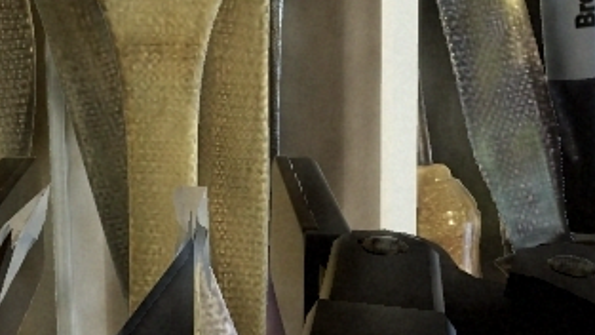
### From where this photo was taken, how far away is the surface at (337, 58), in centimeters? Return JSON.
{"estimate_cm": 26}

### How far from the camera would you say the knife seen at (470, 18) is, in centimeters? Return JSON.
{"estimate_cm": 25}

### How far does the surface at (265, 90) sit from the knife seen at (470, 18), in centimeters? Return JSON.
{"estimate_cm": 8}

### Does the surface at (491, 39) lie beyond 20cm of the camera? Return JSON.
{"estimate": true}

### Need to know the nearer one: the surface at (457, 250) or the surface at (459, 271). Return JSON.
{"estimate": "surface at (459, 271)"}

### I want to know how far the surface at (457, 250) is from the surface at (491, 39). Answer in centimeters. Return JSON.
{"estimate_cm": 7}

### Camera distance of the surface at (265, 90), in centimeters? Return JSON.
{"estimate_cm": 21}

